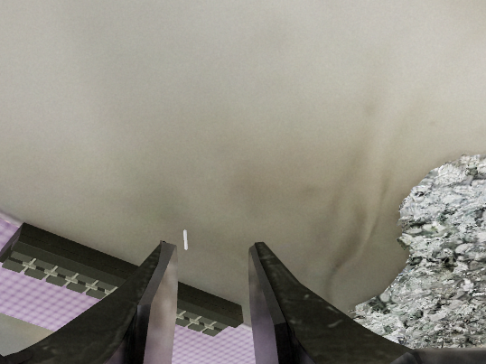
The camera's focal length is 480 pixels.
required lateral move for the dark narrow bar at 46,250:
left
gap fingertips pixel 402,192 (cm):
6.7
end effector to the dark narrow bar at 46,250 axial (cm):
0.5
pixel 23,135 separation from fingertips (cm):
6.0
pixel 31,39 side relative to gripper (left/right):
left
tool tip to pixel 31,39 along axis (cm):
1.8
